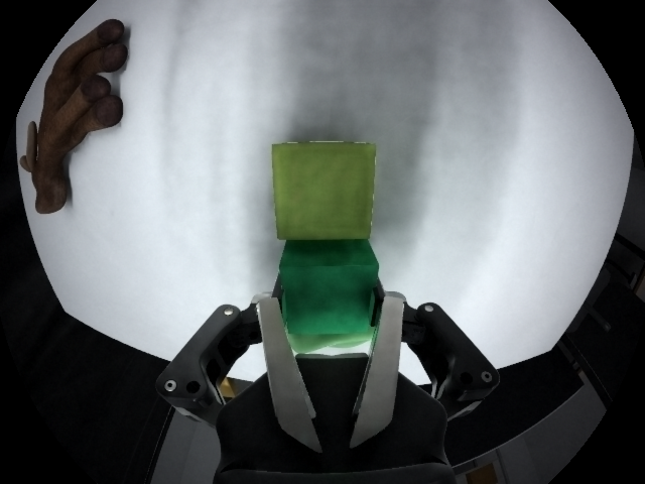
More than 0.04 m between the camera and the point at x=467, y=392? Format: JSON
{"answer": true}

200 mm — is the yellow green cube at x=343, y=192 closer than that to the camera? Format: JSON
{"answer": true}

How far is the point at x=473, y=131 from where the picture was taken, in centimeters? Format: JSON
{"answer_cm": 15}

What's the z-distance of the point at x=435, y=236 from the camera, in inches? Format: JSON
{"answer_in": 7}

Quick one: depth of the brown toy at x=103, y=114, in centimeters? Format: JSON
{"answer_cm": 11}

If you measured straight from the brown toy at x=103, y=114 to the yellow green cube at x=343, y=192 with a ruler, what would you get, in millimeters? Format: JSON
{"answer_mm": 224}

